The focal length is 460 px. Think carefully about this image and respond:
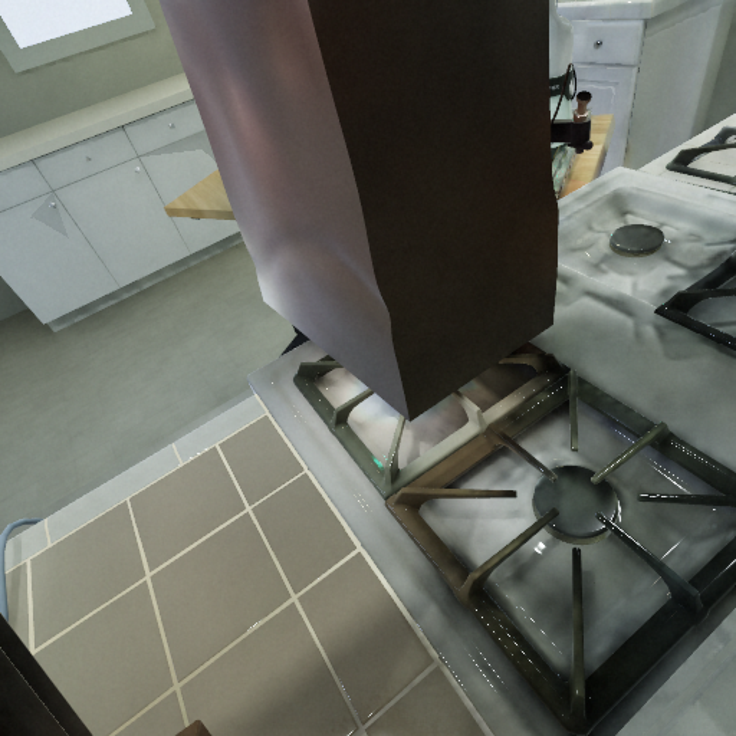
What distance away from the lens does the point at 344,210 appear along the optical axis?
0.349 meters

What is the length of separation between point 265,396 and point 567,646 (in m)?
0.413

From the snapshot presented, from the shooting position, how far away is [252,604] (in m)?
0.408

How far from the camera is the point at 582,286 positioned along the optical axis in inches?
24.90

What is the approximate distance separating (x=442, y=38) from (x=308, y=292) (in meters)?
0.276

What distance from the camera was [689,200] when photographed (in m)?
0.727

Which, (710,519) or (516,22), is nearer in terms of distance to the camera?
(516,22)

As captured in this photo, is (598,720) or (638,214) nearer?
(598,720)

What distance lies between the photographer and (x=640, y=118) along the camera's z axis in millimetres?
1961

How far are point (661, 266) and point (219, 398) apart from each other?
1753 mm

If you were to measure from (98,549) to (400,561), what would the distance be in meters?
0.318

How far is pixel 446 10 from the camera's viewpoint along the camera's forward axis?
0.305m

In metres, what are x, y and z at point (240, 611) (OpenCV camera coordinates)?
(-0.111, 0.213, 0.406)

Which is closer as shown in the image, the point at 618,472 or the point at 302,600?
the point at 302,600

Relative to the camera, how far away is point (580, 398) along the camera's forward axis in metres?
0.507

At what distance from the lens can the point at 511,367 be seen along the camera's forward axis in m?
0.576

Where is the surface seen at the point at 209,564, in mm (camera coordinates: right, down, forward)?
(-152, 188, 445)
